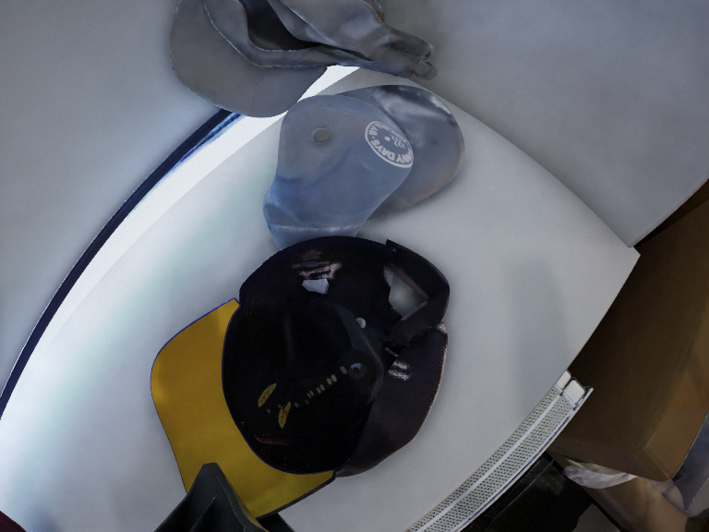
Which object has the greater depth, the point at (x=270, y=66) or the point at (x=350, y=429)? Answer in a sentence.
The point at (x=270, y=66) is further.

Kindly provide the distance between the point at (x=54, y=155) and the light blue cap at (x=411, y=134). [meters] Tell me briefly.
Looks like 0.366 metres.

Compute the norm of the vector from the point at (x=342, y=23) to the black cap at (x=344, y=385). [meters] Tell me briefly.
About 0.306 metres, straight-line.

Check if the light blue cap at (x=411, y=134) is closer to camera than the black cap at (x=344, y=385). Reply YES or NO.
NO

What depth does the camera see the point at (x=429, y=310) at, in meters? Answer in a sentence.
It's 0.261 metres away.

how far apart the point at (x=250, y=441) and the point at (x=330, y=35)
[meters] Answer in a sentence.
It's about 0.360 metres.

How far does the point at (x=342, y=23) lie from the point of view of this shot, in meters? Tell me briefly.
Estimated at 0.242 metres.

How far back from the lens is the point at (x=250, y=441), in meters? Tell me briefly.
Somewhere near 0.232 metres.

